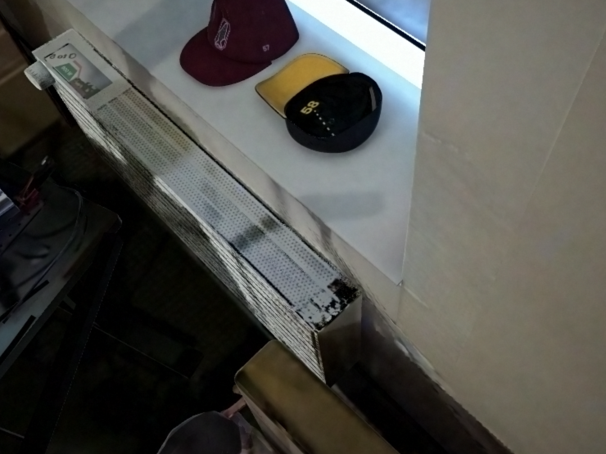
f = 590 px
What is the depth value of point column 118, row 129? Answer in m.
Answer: Roughly 1.37 m.
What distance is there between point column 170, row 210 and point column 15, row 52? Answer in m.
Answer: Roughly 0.80 m.
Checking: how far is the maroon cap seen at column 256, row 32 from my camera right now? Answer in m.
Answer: Roughly 1.17 m.
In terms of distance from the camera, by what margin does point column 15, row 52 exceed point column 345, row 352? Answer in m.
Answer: Roughly 0.47 m.
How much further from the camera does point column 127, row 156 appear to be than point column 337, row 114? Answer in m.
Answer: Roughly 0.34 m.
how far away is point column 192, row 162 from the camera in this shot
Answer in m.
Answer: Roughly 1.31 m.
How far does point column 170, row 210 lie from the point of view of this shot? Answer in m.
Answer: Roughly 1.50 m.
